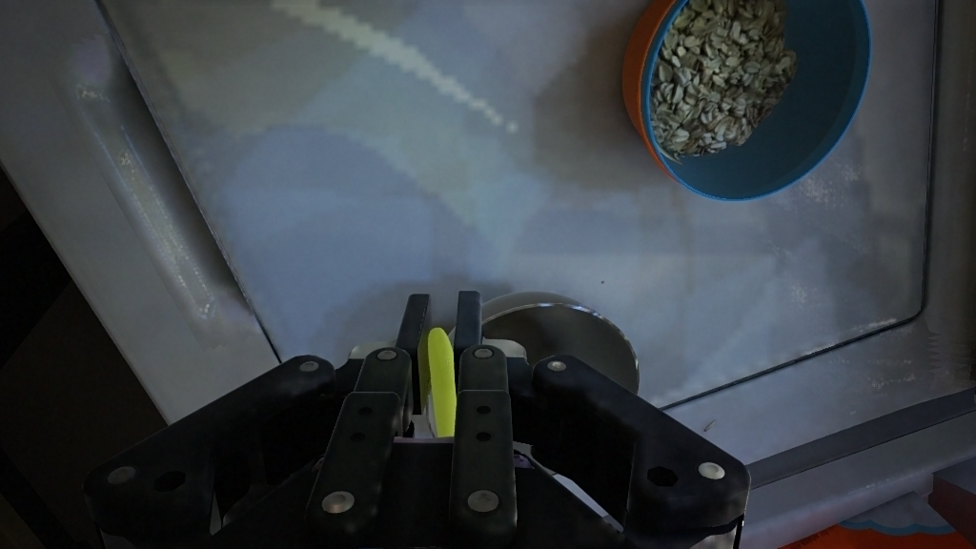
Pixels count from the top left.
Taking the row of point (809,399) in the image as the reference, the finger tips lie above it.
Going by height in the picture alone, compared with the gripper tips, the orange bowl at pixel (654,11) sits higher.
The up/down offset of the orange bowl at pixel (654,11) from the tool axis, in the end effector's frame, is 0.08 m up.
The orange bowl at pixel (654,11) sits 0.21 m from the gripper's fingertips.
